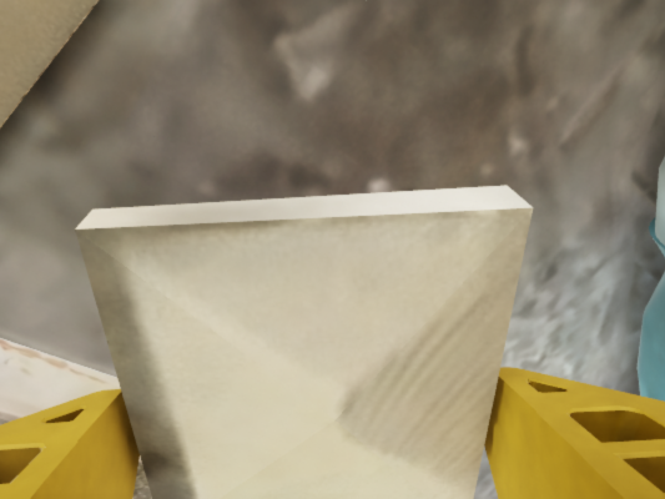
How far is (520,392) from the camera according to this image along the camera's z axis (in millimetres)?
80

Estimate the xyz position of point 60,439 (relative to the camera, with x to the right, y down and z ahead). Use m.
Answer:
(-0.038, 0.027, 0.069)

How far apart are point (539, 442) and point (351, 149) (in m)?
0.08

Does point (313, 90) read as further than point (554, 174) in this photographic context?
No

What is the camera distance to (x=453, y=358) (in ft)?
0.26

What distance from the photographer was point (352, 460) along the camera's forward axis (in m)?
0.09

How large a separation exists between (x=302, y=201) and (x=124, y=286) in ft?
0.10

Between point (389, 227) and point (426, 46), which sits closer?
point (389, 227)

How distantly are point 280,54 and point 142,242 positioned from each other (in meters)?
0.07

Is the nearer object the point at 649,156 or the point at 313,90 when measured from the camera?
the point at 313,90

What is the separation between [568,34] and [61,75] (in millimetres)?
124

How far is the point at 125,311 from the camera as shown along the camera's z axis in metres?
0.07

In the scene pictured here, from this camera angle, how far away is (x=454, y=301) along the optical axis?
0.247 ft

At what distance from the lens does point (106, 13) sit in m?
0.10

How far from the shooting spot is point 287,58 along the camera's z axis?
117 millimetres

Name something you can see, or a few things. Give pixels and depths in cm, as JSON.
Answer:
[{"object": "light wooden pyramid block", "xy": [401, 336], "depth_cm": 7.7}]

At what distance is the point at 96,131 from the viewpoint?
0.11m

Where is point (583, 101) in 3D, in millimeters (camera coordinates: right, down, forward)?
(71, -42, 141)
